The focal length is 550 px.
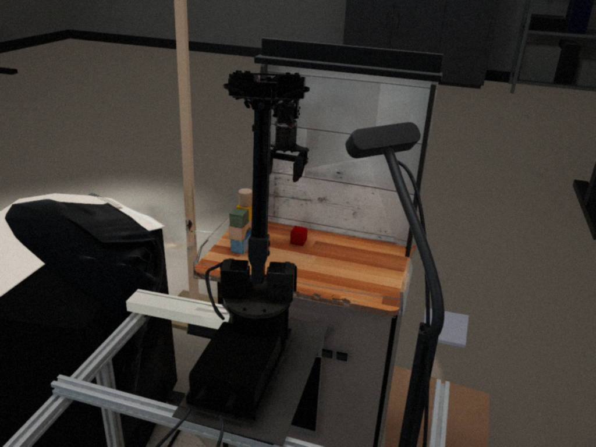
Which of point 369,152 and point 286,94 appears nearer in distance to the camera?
point 369,152

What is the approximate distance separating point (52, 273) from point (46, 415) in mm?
422

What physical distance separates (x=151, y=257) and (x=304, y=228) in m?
0.327

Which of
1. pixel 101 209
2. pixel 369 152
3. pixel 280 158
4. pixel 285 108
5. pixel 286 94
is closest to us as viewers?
pixel 369 152

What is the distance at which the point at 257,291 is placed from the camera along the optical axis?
2.638 ft

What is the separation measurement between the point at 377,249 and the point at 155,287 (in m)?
0.486

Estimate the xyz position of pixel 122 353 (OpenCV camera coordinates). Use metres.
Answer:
(-0.327, 0.242, 1.018)

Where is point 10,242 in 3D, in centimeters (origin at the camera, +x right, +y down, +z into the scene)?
(-62.7, 4.3, 119.2)

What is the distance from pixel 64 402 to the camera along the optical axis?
771 mm

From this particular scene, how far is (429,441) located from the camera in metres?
0.734

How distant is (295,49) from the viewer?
1.051 m

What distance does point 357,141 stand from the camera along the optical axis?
2.054ft

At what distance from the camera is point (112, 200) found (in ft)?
4.605

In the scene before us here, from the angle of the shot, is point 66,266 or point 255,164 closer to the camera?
point 255,164

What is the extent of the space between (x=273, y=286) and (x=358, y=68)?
470mm

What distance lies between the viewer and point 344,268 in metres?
1.074

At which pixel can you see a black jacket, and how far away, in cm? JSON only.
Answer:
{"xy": [110, 269], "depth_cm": 107.2}

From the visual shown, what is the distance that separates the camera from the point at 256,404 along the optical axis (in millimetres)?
705
